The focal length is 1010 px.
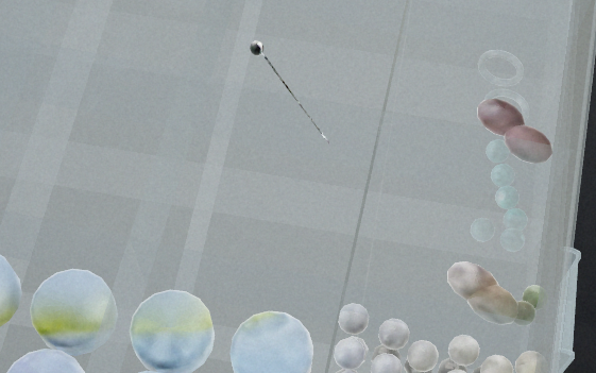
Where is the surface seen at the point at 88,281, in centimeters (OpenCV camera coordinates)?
(-5.6, 2.5, 27.1)

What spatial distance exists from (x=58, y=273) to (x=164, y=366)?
0.128 feet

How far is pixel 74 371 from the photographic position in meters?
0.260

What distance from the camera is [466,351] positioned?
0.850 ft

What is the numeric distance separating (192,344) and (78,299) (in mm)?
34

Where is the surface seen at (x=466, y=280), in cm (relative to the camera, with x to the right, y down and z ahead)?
(4.6, 2.5, 27.4)

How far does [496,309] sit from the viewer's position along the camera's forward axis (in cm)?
27.1

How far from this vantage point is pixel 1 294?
0.269m

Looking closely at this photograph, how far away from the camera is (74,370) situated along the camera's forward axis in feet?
0.853

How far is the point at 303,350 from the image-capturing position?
263 mm

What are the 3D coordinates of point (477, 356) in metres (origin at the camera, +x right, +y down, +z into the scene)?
(0.047, 0.044, 0.261)

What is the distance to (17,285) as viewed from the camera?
0.275 m

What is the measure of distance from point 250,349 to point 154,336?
0.025 m

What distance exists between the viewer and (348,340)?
0.261 metres

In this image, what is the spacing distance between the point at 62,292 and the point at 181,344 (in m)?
0.035

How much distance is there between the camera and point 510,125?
297 millimetres

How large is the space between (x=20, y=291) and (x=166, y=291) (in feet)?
0.135
